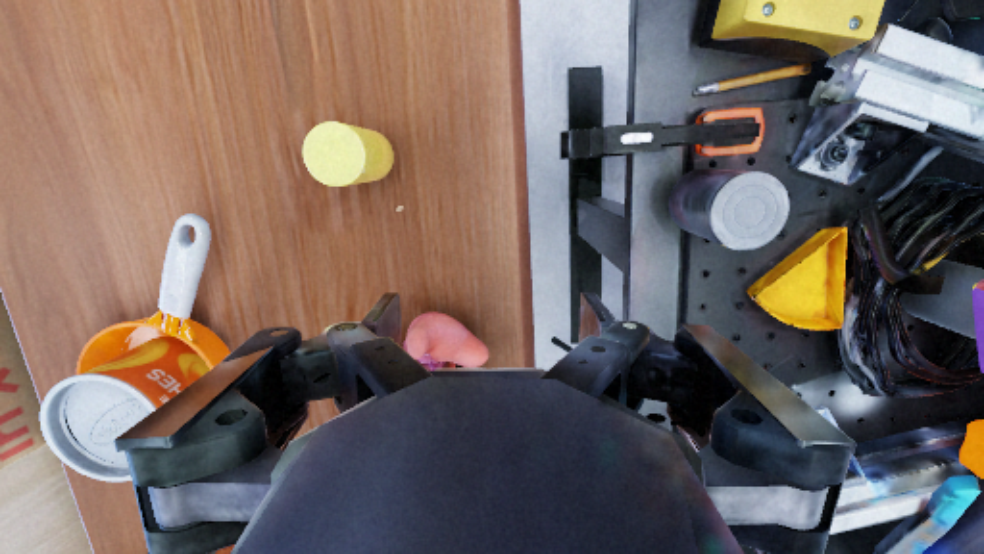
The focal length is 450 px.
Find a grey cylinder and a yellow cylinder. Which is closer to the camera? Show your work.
Grey cylinder: pixel (713, 202), depth ≈ 24.5 cm
Yellow cylinder: pixel (348, 158), depth ≈ 20.9 cm
Depths: 20.9 < 24.5
Closer to the camera: yellow cylinder
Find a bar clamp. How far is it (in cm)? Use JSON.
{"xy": [738, 139], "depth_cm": 28.8}
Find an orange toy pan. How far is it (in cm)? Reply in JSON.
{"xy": [102, 345], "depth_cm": 27.9}
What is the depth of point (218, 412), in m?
0.09
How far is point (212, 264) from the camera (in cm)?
28.6
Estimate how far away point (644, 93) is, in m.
0.30
